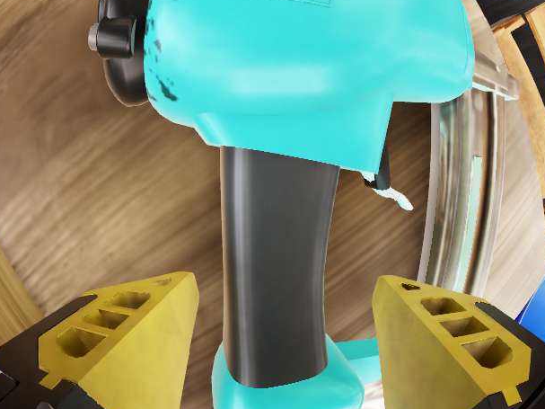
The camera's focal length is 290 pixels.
Depth comparison of the point at column 180, row 203 and the point at column 109, row 312: the farther is the point at column 180, row 203.
Between the point at column 259, row 89 and the point at column 303, row 239, the one that lies farther from the camera is the point at column 303, row 239.
In camera coordinates, the point at column 39, row 208 has a depth of 0.108 meters.
